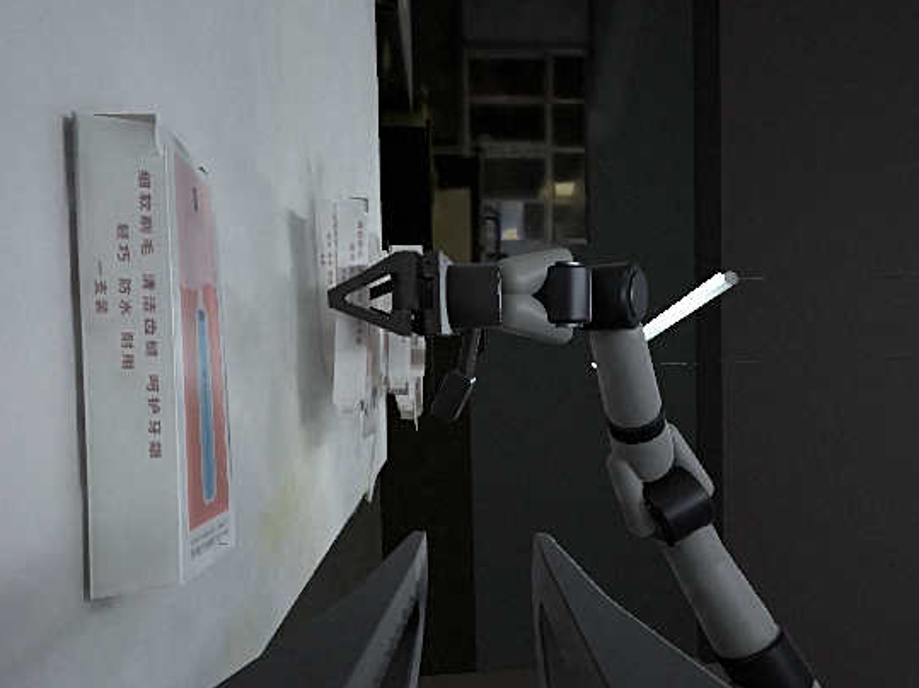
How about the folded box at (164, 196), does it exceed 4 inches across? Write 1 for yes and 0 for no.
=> 0
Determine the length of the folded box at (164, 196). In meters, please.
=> 0.17 meters
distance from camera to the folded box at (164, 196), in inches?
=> 7 inches
